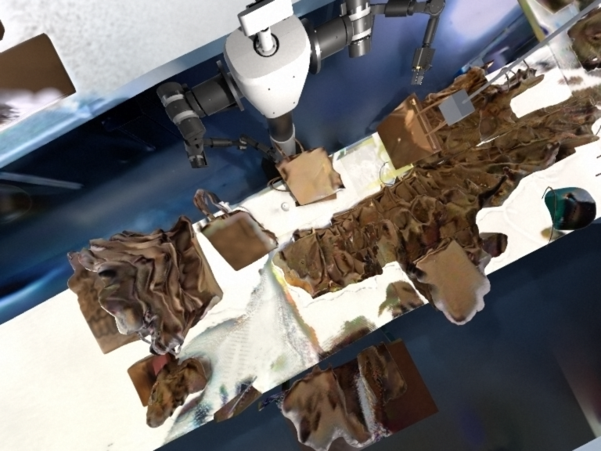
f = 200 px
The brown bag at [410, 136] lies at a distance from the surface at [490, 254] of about 0.88 metres.
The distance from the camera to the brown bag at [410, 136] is 1.24 metres.
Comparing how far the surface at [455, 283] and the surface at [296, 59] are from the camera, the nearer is the surface at [296, 59].
